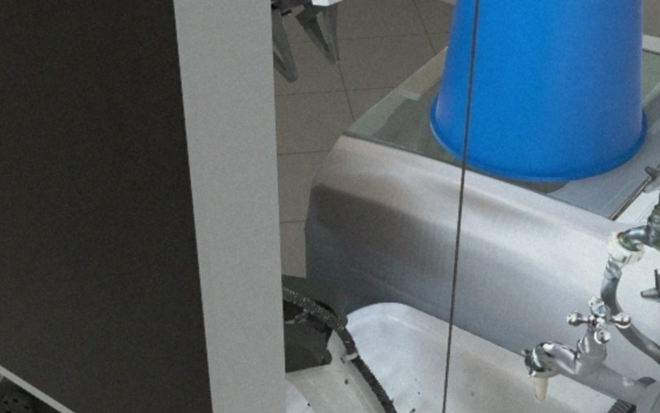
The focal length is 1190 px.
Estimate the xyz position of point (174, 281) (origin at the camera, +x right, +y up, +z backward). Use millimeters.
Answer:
(-76, -36, -580)

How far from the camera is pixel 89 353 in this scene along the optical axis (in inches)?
26.48

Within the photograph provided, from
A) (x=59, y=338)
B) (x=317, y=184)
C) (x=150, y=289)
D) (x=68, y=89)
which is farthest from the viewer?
(x=317, y=184)

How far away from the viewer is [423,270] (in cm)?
157.2

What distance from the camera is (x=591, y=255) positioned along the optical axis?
1412mm

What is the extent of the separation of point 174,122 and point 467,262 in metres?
1.039

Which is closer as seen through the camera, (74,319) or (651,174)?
(74,319)

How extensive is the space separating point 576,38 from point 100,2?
99.9 centimetres

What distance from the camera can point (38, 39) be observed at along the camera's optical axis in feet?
1.807

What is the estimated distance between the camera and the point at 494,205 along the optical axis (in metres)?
1.479

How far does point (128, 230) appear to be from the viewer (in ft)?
1.914

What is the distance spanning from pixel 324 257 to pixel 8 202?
1.069 metres

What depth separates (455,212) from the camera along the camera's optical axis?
1.505m

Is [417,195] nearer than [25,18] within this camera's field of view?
No

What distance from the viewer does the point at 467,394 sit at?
4.861 feet

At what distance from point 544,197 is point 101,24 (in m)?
1.032

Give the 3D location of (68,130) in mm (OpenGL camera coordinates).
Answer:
(-124, 36, -573)

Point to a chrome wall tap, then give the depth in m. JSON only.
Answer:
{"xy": [546, 364], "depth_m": 1.037}
